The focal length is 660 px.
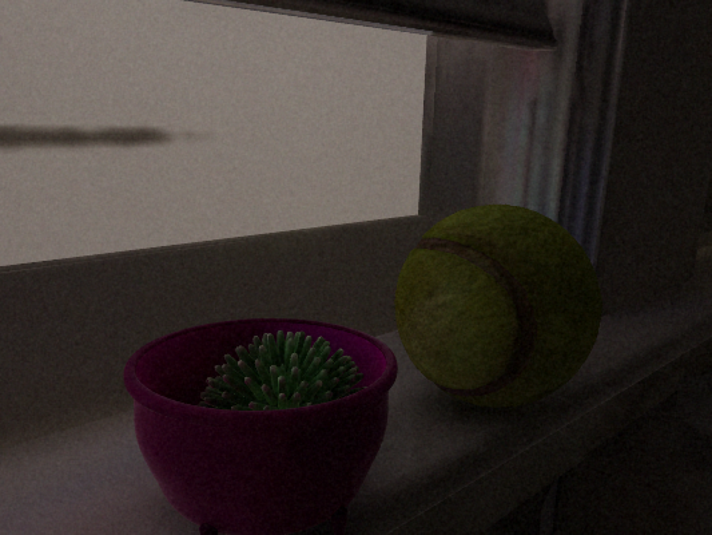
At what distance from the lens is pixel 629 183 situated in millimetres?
302

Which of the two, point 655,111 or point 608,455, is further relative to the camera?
point 608,455

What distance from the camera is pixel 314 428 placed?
0.403 ft

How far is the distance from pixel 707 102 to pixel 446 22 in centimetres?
21.1

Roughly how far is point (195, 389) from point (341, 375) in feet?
0.151

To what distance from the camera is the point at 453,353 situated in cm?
18.5

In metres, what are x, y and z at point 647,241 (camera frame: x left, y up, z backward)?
(-0.145, 0.013, -0.329)

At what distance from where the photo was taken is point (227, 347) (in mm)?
170

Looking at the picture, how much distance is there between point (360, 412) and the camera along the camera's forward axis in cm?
12.9

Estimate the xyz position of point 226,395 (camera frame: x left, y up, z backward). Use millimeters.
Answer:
(26, -26, -134)

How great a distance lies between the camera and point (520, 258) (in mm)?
180

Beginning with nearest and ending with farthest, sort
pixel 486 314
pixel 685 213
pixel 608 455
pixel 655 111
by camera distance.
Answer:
pixel 486 314 < pixel 655 111 < pixel 608 455 < pixel 685 213

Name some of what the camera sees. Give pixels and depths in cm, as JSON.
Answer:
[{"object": "tennis ball", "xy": [496, 332], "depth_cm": 17.8}]

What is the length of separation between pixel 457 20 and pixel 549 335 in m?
0.107

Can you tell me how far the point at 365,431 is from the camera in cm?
13.2

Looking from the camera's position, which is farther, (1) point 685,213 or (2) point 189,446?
(1) point 685,213

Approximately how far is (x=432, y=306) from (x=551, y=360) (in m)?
0.036

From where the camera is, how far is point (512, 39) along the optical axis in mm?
236
